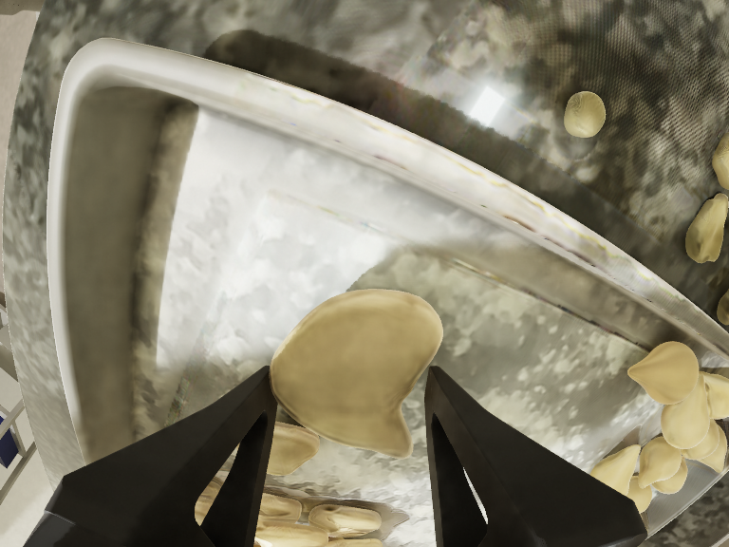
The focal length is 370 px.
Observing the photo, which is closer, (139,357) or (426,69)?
(426,69)

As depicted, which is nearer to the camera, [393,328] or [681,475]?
[393,328]

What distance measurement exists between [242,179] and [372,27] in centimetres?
6.2

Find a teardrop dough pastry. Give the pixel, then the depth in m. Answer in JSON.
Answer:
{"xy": [663, 367], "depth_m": 0.120}

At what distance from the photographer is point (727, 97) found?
0.282 ft

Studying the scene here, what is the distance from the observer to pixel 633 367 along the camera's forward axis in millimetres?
131

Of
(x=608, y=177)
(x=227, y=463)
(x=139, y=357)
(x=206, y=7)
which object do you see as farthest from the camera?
(x=227, y=463)

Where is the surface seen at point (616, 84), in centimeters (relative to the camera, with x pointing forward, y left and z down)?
(9.2, -8.5, -6.4)

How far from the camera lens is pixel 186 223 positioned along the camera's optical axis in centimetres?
11.5

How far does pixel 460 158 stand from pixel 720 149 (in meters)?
0.130

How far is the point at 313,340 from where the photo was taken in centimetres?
9.3

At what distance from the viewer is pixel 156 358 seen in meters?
0.143

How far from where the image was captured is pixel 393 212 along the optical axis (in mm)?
113

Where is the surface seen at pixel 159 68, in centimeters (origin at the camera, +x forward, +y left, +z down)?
(6.0, 4.3, -4.3)

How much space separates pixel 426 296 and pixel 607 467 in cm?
16.8

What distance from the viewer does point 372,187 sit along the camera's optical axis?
0.360ft

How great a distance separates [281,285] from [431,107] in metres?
0.076

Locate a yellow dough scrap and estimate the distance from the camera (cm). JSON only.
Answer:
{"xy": [710, 222], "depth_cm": 10.1}

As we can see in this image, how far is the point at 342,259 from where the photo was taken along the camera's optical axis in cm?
12.0
